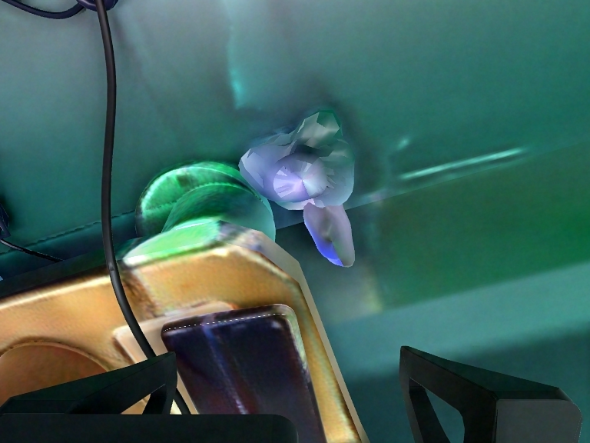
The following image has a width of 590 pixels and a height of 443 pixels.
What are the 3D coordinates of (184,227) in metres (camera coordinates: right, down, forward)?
(-0.054, 0.003, 0.221)

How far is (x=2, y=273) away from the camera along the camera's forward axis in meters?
0.311

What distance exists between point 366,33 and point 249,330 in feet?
0.529

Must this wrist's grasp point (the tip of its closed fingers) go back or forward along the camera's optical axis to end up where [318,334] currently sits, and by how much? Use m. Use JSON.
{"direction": "forward", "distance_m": 0.057}

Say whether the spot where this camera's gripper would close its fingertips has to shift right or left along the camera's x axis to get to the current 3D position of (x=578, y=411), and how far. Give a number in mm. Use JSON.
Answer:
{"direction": "right", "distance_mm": 67}

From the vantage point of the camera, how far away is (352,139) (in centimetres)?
25.8

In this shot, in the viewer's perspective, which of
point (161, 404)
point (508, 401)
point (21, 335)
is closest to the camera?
point (508, 401)

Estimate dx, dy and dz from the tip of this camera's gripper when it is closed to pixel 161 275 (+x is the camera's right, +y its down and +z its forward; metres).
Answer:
(-0.061, -0.031, 0.036)

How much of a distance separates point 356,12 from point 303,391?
0.662ft

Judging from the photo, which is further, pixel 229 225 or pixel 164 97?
pixel 164 97

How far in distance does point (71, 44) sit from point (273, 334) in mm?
181

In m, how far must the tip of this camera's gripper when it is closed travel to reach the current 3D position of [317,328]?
0.058

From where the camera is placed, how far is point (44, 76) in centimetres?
24.0

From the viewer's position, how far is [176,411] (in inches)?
10.71

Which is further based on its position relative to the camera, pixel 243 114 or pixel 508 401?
pixel 243 114

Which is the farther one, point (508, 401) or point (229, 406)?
point (229, 406)

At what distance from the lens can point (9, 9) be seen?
8.76 inches

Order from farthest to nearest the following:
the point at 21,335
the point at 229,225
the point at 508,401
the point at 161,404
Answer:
the point at 21,335 → the point at 229,225 → the point at 161,404 → the point at 508,401

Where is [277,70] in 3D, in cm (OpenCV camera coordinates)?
(-0.9, -8.0, 23.8)

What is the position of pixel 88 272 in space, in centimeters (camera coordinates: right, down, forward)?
(-9.9, 2.4, 21.5)

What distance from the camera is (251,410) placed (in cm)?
25.8

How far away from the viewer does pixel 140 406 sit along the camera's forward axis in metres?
0.269

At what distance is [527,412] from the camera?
0.332ft

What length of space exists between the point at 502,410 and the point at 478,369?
0.092 ft

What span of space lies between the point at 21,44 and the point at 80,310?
0.459 ft

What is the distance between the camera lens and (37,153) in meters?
0.263

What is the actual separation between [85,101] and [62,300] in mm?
108
